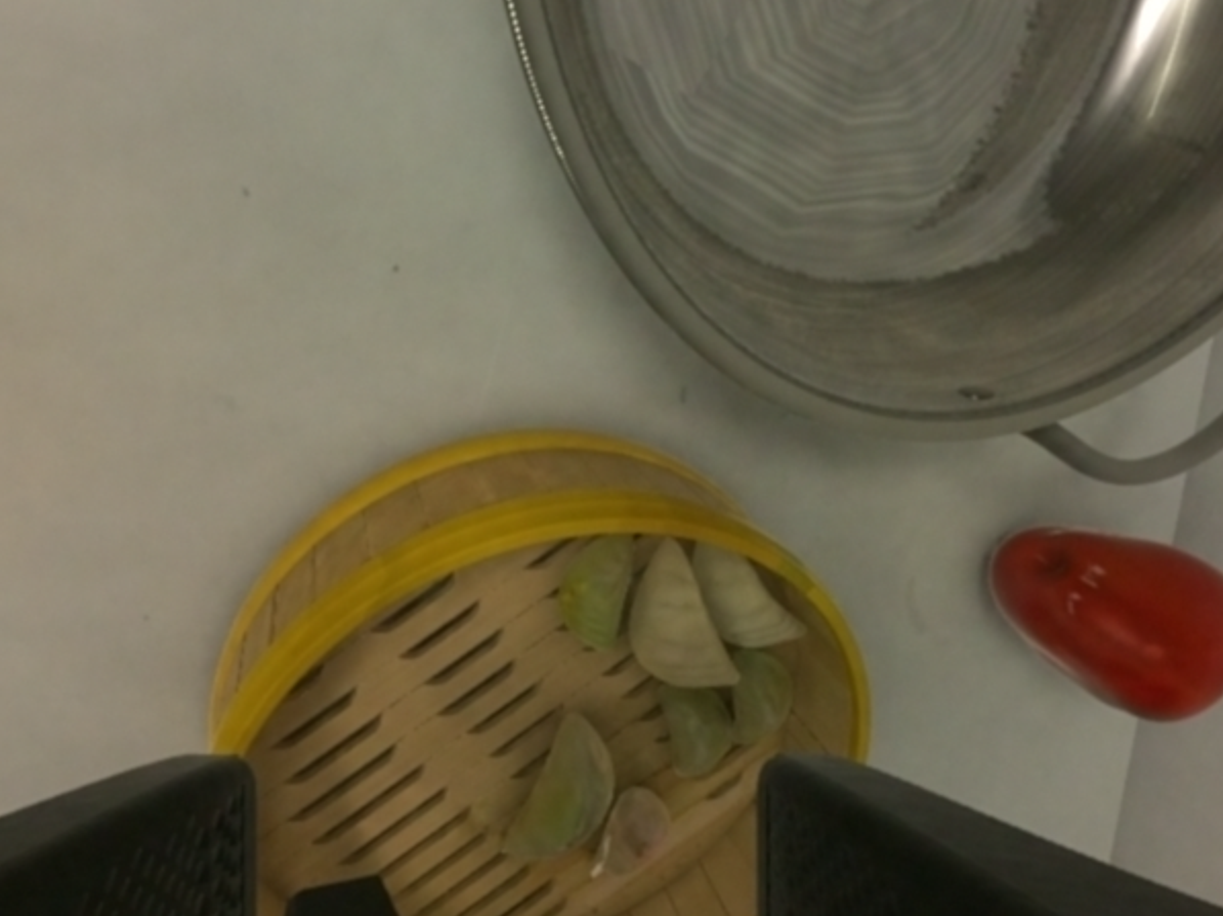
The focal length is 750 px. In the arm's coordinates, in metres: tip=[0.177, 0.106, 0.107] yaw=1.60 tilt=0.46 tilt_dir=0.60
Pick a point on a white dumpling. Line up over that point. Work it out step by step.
White dumpling: pixel (675, 621)
Spot straight below the gripper: (368, 351)
Error right in the image ≈ 0.086 m
Error up in the image ≈ -0.084 m
Image right, in the arm's axes = (cos(yaw), sin(yaw)) = (cos(1.60), sin(1.60)) = (-0.029, 1.000)
Image up, in the arm's axes = (-sin(yaw), cos(yaw)) = (-1.000, -0.029)
Move = error right × image right + error up × image up = 0.086 × (-0.029, 1.000) + (-0.084) × (-1.000, -0.029) = (0.082, 0.088) m
New position = tip + move = (0.177, 0.106) + (0.082, 0.088) = (0.259, 0.194) m
Distance to move = √(0.082² + 0.088²) = 0.120 m
Lined up already (within 0.02 m)? 0.120 ≥ 0.02, so no
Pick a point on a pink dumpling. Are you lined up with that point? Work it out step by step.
Pink dumpling: pixel (636, 837)
Spot straight below the gripper: (368, 351)
Error right in the image ≈ 0.076 m
Error up in the image ≈ -0.171 m
Image right, in the arm's axes = (cos(yaw), sin(yaw)) = (cos(1.60), sin(1.60)) = (-0.029, 1.000)
Image up, in the arm's axes = (-sin(yaw), cos(yaw)) = (-1.000, -0.029)
Move = error right × image right + error up × image up = 0.076 × (-0.029, 1.000) + (-0.171) × (-1.000, -0.029) = (0.169, 0.081) m
New position = tip + move = (0.177, 0.106) + (0.169, 0.081) = (0.346, 0.187) m
Distance to move = √(0.169² + 0.081²) = 0.187 m
Lined up (within 0.02 m)? 0.187 ≥ 0.02, so no
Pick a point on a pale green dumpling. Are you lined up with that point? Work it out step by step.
Pale green dumpling: pixel (550, 833)
Spot straight below the gripper: (368, 351)
Error right in the image ≈ 0.044 m
Error up in the image ≈ -0.160 m
Image right, in the arm's axes = (cos(yaw), sin(yaw)) = (cos(1.60), sin(1.60)) = (-0.029, 1.000)
Image up, in the arm's axes = (-sin(yaw), cos(yaw)) = (-1.000, -0.029)
Move = error right × image right + error up × image up = 0.044 × (-0.029, 1.000) + (-0.160) × (-1.000, -0.029) = (0.159, 0.049) m
New position = tip + move = (0.177, 0.106) + (0.159, 0.049) = (0.336, 0.155) m
Distance to move = √(0.159² + 0.049²) = 0.166 m
Lined up (within 0.02 m)? 0.166 ≥ 0.02, so no
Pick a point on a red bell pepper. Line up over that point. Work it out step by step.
Red bell pepper: pixel (1187, 648)
Spot straight below the gripper: (368, 351)
Error right in the image ≈ 0.284 m
Error up in the image ≈ -0.116 m
Image right, in the arm's axes = (cos(yaw), sin(yaw)) = (cos(1.60), sin(1.60)) = (-0.029, 1.000)
Image up, in the arm's axes = (-sin(yaw), cos(yaw)) = (-1.000, -0.029)
Move = error right × image right + error up × image up = 0.284 × (-0.029, 1.000) + (-0.116) × (-1.000, -0.029) = (0.108, 0.287) m
New position = tip + move = (0.177, 0.106) + (0.108, 0.287) = (0.285, 0.393) m
Distance to move = √(0.108² + 0.287²) = 0.307 m
Lined up already (within 0.02 m)? 0.307 ≥ 0.02, so no
